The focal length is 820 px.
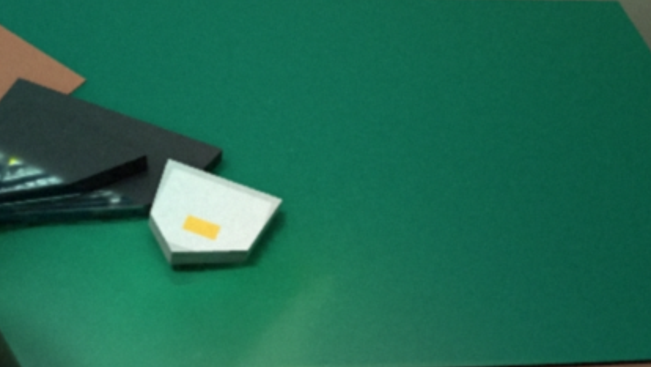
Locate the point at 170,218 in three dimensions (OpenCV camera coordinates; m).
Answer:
(-0.151, 0.033, 0.801)

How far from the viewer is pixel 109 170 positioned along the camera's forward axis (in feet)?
2.711

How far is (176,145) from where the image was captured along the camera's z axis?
892 millimetres

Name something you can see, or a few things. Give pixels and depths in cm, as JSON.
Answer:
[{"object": "dark glossy slab", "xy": [44, 156], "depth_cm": 82.5}]

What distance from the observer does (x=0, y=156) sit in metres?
0.818

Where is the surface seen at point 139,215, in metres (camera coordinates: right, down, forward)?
(-0.190, 0.032, 0.838)

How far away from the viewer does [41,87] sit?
93.2cm

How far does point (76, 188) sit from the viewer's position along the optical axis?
0.814 metres

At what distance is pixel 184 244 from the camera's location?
30.93 inches

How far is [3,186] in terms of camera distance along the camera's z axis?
0.792 meters

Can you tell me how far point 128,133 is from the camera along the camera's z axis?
0.897 m
